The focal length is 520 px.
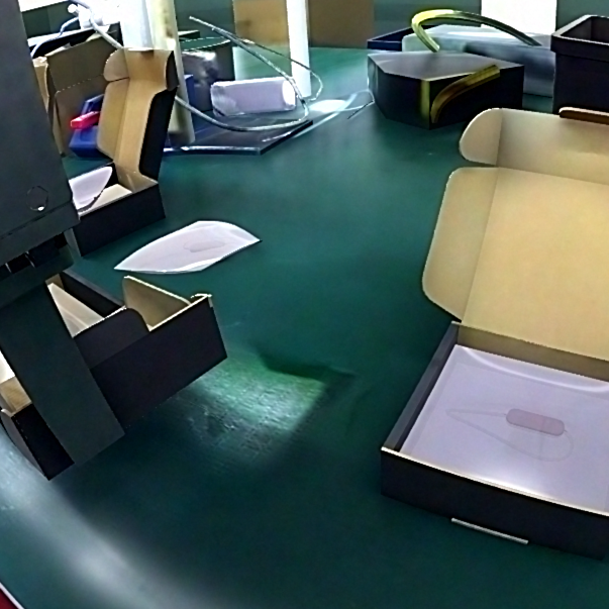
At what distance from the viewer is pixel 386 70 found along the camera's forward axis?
0.626m

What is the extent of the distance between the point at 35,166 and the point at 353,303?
257 millimetres

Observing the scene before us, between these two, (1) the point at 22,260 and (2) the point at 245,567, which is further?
(2) the point at 245,567

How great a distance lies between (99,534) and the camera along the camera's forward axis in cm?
21.3

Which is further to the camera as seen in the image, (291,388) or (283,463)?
(291,388)

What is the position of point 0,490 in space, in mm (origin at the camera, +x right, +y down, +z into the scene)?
(-160, 102, 231)

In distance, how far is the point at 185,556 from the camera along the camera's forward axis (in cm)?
20.4

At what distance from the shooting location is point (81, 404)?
0.166 metres

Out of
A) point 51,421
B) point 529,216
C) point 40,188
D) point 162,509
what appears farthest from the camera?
point 529,216

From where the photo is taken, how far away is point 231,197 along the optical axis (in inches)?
19.16

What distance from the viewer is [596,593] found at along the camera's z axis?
16.5cm

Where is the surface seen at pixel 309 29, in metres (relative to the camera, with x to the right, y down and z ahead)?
(0.005, -0.694, 1.185)

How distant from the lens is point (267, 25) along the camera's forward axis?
124.2 centimetres

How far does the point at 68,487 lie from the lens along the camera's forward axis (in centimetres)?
23.4

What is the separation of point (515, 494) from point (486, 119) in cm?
18.6

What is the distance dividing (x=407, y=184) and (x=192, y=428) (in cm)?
32.2

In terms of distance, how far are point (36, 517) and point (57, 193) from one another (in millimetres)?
189
